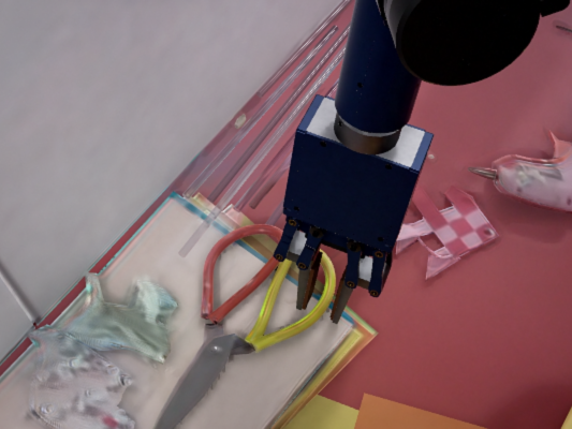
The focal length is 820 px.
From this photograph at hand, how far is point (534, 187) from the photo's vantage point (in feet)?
2.313

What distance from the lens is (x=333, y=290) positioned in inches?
26.46

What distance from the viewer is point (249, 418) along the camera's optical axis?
0.627 meters

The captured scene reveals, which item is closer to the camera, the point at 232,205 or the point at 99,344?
the point at 99,344

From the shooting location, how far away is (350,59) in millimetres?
463

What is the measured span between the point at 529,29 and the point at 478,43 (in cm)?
2.2

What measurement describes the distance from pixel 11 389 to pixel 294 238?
0.253 metres

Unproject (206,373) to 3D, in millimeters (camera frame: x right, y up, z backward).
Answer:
(-62, -125, -642)

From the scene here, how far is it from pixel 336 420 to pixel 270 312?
0.102 m

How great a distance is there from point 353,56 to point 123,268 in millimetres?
327

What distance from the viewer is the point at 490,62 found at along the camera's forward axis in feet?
1.190

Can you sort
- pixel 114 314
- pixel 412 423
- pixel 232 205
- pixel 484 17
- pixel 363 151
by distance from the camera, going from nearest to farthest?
pixel 484 17 → pixel 363 151 → pixel 412 423 → pixel 114 314 → pixel 232 205

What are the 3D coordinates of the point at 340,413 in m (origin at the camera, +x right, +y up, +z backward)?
(0.042, -0.154, -0.631)

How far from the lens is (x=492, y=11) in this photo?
0.341 meters

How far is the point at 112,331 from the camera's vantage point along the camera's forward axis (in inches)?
26.02

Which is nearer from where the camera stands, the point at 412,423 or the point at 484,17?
the point at 484,17

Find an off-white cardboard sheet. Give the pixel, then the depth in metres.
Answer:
[184,333], 0.666 metres

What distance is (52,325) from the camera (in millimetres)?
672
